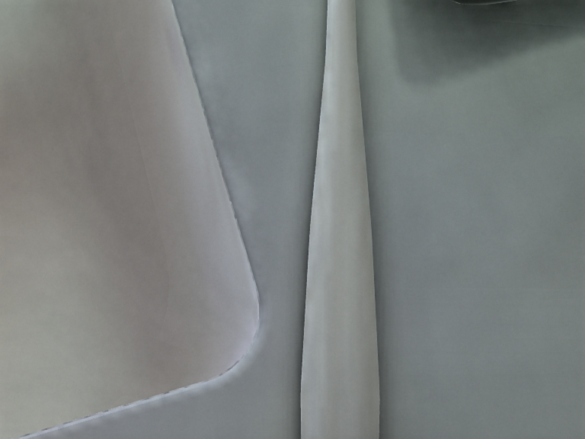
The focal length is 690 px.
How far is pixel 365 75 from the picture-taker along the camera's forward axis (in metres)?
0.135

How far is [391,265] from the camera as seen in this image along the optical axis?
11.8cm

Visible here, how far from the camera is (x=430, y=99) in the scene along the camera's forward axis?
0.435 ft

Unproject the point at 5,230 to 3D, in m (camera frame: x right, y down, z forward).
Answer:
(-0.109, 0.004, 0.263)

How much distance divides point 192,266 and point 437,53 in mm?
105

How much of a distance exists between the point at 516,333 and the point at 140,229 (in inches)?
6.19

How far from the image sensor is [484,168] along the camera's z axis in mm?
126

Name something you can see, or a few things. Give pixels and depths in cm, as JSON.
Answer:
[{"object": "white toothbrush", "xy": [342, 318], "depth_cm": 10.7}]

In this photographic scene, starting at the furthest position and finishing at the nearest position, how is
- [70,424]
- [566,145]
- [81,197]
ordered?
[81,197], [566,145], [70,424]

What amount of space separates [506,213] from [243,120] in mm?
51

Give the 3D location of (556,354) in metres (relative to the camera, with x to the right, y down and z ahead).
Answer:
(0.042, 0.022, 0.111)

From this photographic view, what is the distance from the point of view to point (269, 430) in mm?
106

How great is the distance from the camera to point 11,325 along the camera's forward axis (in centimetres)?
24.2

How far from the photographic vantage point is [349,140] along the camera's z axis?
0.398 feet

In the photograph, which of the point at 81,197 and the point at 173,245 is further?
the point at 81,197

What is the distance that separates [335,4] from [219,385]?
0.076 m

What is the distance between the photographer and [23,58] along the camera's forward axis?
0.296 meters

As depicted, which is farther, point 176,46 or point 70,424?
point 176,46
